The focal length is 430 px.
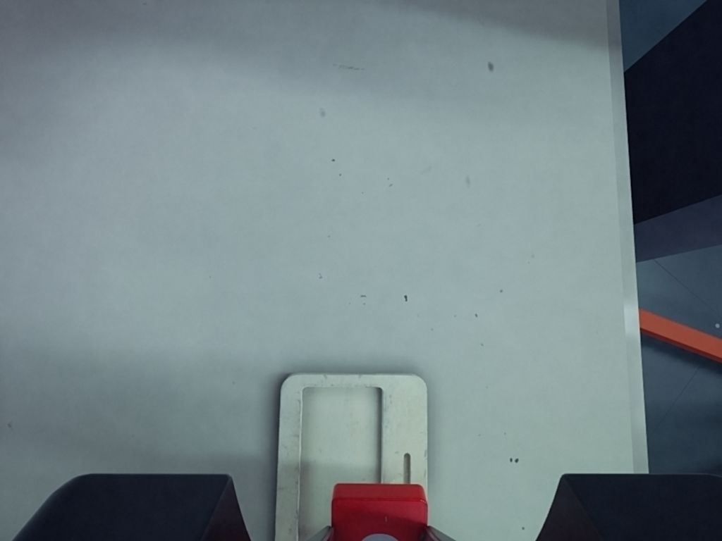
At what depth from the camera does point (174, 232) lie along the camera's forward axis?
0.635 ft

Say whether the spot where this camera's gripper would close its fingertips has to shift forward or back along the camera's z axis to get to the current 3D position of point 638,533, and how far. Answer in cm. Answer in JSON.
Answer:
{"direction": "back", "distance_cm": 10.3}

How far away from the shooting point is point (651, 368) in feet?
3.335

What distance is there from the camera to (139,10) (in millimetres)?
206

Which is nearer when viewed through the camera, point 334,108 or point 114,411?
point 114,411

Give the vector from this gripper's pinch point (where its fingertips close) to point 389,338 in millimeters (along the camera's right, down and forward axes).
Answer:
(8, -59, 49)

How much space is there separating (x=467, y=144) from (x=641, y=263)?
1049 millimetres

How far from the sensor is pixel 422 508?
140 millimetres

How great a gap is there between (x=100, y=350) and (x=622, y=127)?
26.5 cm

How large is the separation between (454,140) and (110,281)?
16.9 centimetres

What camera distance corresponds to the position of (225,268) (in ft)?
0.634

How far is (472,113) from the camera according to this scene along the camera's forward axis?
0.211 m

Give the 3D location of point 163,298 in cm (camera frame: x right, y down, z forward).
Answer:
(-8.6, 1.2, 19.0)

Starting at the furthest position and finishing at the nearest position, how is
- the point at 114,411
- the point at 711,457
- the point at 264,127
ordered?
the point at 711,457 → the point at 264,127 → the point at 114,411

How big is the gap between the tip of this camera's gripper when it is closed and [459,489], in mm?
57

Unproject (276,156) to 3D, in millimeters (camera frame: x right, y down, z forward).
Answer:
(-39, -53, 202)

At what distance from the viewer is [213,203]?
0.645 ft

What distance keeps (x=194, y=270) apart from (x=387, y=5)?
0.159 metres

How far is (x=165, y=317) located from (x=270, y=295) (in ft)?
0.150

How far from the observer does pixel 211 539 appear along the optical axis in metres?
0.045

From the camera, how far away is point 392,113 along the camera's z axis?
0.208 m

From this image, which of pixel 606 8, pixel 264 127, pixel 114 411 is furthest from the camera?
pixel 606 8

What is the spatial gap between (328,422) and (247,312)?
59mm

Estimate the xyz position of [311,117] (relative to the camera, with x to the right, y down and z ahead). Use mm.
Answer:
(-23, -72, 205)

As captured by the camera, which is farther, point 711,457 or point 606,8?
point 711,457

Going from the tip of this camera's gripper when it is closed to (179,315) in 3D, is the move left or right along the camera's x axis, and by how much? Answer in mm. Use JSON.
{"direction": "left", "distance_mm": 84}

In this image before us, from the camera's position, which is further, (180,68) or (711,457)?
(711,457)
